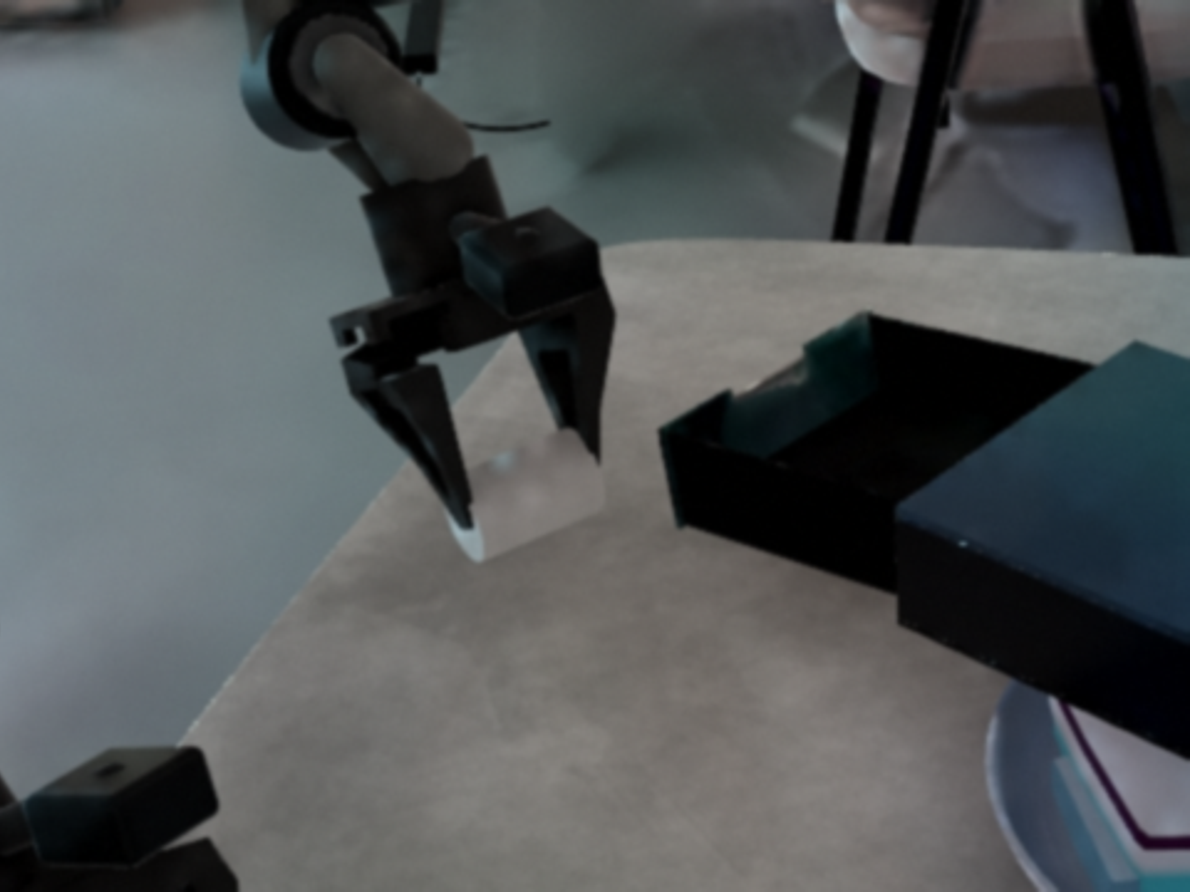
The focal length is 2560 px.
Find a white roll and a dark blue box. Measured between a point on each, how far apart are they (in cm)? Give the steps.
White roll: at (521, 486), depth ≈ 107.0 cm
Dark blue box: at (888, 432), depth ≈ 111.9 cm
Offset across the image ≈ 16.4 cm
Depth offset = 111.9 − 107.0 = 4.9 cm
Straight-line distance = √(offset across the image² + depth offset²) = √(16.4² + 4.9²) = 17.1 cm
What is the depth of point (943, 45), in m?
2.100
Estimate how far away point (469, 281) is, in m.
1.000
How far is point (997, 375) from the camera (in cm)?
109.5
